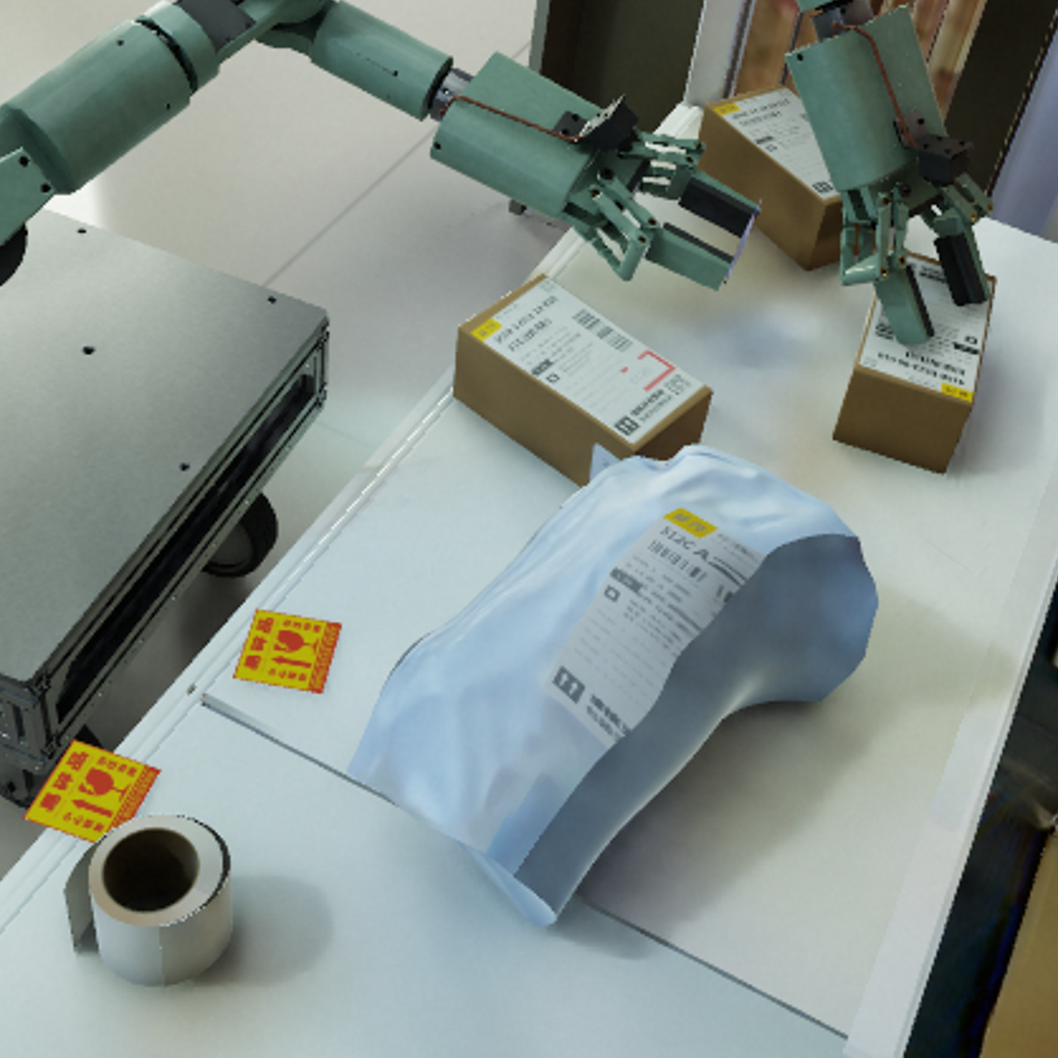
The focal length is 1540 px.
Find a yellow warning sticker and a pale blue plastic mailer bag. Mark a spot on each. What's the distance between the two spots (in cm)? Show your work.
Yellow warning sticker: pixel (102, 788), depth ≈ 76.8 cm
Pale blue plastic mailer bag: pixel (545, 745), depth ≈ 69.8 cm
Offset in the image plane ≈ 22.5 cm
Depth offset = 76.8 - 69.8 = 7.0 cm
Straight-line distance = √(offset in the image plane² + depth offset²) = √(22.5² + 7.0²) = 23.6 cm
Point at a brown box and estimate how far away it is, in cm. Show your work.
Pixel: (515, 368)
Opposite edges: (532, 452), (619, 326)
Size in the image = √((619 - 532)² + (452 - 326)²) = 153 px
Real size ≈ 9.7 cm
Depth = focal length · real size / size in the image = 1540 · 9.7 / 153 = 97.6 cm
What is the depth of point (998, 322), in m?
1.143
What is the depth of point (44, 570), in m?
1.318
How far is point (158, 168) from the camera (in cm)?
236.2
